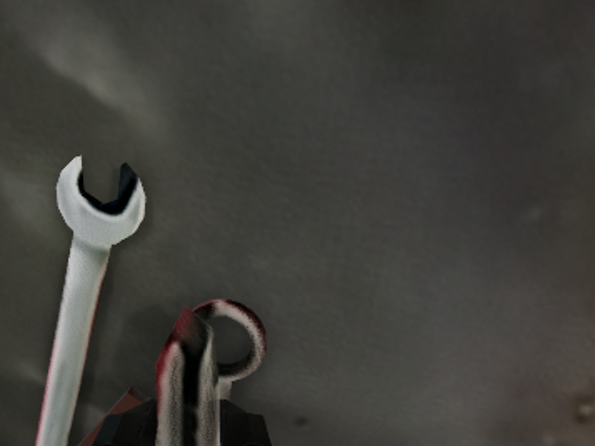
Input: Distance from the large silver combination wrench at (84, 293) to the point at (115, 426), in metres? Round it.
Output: 0.06 m.
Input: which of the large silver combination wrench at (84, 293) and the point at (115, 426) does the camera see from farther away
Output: The large silver combination wrench at (84, 293).
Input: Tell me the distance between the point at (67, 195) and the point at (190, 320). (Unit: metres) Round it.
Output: 0.06 m.
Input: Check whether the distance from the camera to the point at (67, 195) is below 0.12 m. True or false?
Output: False.
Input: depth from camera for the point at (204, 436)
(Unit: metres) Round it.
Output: 0.18 m.
